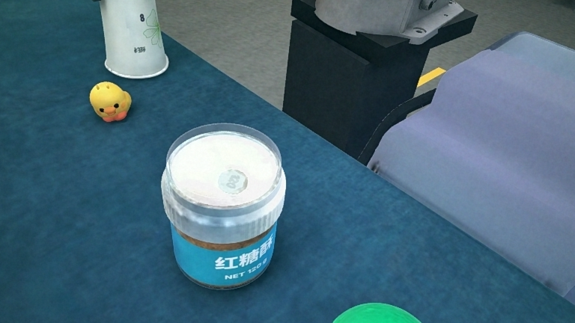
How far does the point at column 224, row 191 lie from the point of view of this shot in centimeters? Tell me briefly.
The camera is 24 centimeters from the point at column 224, row 191.
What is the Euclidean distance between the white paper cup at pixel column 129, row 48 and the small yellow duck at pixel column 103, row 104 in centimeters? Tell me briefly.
8 centimeters or so.
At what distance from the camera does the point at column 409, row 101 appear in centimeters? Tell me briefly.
55 centimeters.
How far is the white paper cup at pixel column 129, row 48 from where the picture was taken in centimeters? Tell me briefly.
Roughly 43 centimeters from the viewpoint.
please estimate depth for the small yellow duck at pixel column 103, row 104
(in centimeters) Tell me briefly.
Close to 39 centimeters.
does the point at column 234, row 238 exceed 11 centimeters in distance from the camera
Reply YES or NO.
YES
